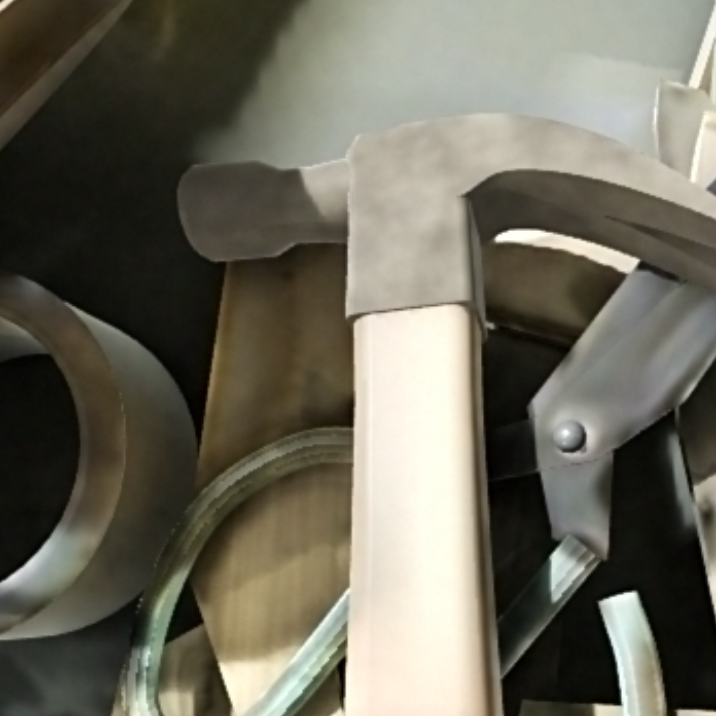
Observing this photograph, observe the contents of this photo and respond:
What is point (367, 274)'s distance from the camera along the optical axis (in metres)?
0.186

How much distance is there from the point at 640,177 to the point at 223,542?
14.0 centimetres

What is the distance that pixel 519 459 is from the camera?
7.24 inches

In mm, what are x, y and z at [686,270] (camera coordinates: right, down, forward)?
(80, -20, 187)

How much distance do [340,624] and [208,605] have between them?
0.043 m

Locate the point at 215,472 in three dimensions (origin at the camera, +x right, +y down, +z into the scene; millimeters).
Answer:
(-39, 33, 217)

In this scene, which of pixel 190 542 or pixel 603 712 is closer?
pixel 603 712

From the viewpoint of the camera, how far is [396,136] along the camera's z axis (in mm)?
200

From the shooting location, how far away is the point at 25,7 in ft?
0.504

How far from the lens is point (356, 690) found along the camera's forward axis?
0.483ft

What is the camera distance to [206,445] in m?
0.219

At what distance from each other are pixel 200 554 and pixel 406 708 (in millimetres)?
87

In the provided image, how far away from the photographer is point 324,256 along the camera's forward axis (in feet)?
0.749

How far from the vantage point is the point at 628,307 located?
192 millimetres

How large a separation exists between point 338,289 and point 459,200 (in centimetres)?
5.1
